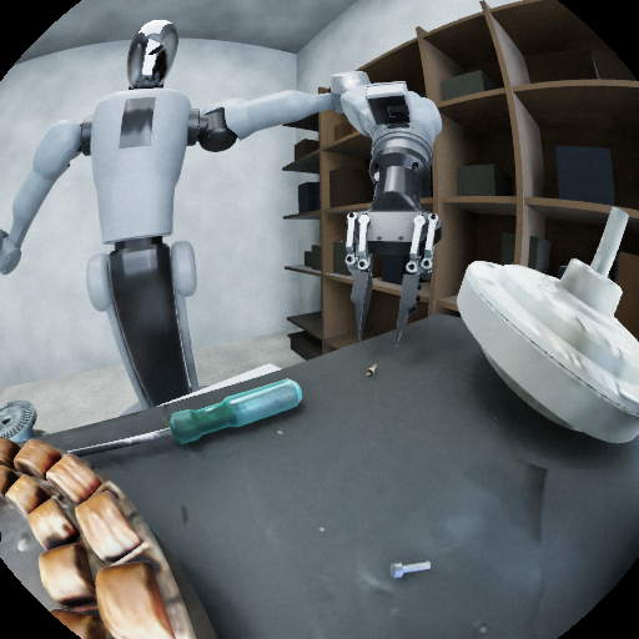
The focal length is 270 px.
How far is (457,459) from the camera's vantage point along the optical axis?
0.116 metres

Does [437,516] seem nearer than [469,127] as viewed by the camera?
Yes

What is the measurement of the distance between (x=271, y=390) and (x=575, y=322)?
17.5 centimetres

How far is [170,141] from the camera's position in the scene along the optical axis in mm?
443

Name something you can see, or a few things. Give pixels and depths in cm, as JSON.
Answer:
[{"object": "cream fan motor housing", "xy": [569, 360], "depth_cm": 8.6}, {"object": "long green screwdriver", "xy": [257, 408], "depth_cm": 14.7}]

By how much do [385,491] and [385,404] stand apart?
0.071 m

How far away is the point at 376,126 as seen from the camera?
280mm

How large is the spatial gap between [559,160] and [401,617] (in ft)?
2.947

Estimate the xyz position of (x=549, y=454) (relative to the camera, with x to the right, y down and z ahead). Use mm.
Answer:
(129, 76, 102)

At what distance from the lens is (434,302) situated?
885 millimetres

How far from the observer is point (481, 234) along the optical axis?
952 mm

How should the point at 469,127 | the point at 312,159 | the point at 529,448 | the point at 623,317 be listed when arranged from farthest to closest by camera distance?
1. the point at 312,159
2. the point at 469,127
3. the point at 623,317
4. the point at 529,448

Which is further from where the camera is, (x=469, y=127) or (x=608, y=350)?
(x=469, y=127)

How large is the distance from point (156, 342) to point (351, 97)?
26.12 inches

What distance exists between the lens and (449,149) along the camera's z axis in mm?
765

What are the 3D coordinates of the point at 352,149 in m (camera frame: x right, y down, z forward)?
(0.172, -0.887, 1.233)

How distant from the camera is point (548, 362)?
0.306 ft

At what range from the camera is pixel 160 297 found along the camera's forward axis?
54.3 cm
